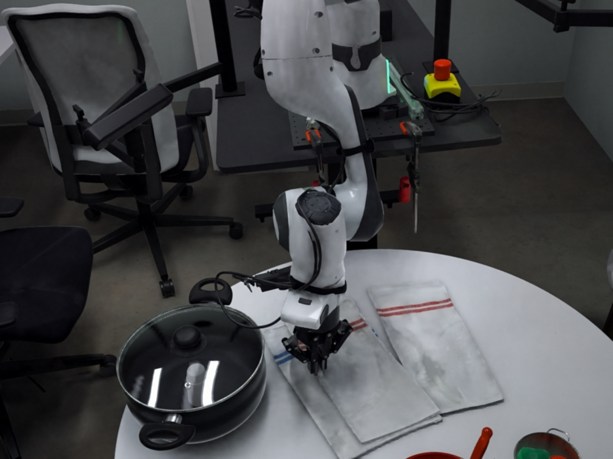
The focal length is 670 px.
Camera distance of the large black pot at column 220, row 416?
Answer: ~1.06 m
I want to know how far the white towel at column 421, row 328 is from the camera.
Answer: ~1.29 m
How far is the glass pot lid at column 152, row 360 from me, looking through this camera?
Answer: ~1.09 m
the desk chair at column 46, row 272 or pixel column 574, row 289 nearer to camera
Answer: the desk chair at column 46, row 272
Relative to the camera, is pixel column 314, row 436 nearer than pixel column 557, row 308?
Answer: yep
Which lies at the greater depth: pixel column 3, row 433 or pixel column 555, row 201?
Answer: pixel column 555, row 201
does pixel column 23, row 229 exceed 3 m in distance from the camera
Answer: nope
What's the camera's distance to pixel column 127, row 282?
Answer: ~2.56 m
